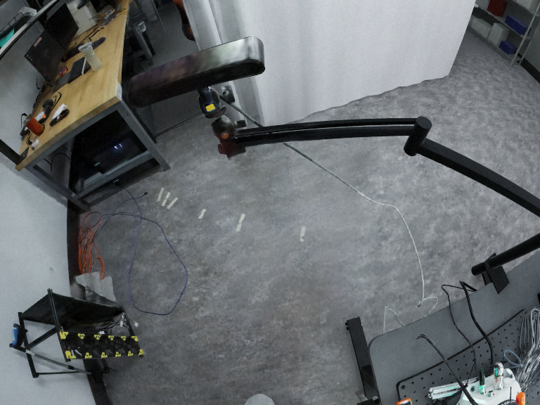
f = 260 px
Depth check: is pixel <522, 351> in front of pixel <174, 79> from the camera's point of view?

Nope.

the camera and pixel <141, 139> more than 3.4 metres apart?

Nope.

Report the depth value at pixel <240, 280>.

Around 1.45 metres.

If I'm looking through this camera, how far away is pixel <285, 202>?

Around 1.64 metres.

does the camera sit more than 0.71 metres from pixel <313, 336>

Yep.

